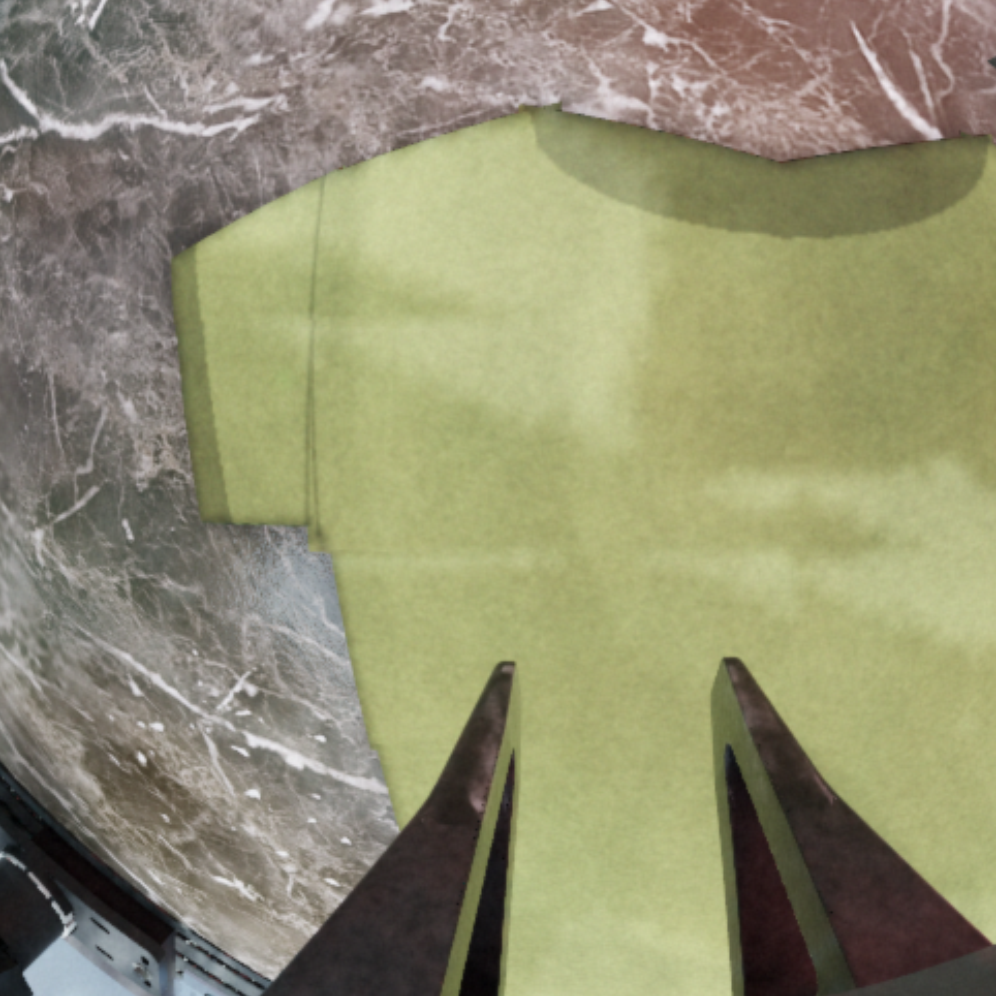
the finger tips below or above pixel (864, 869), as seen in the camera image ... above
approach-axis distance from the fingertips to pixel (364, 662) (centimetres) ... 5
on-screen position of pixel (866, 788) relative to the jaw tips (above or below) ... below
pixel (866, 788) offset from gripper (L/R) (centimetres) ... right by 10
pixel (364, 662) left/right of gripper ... left
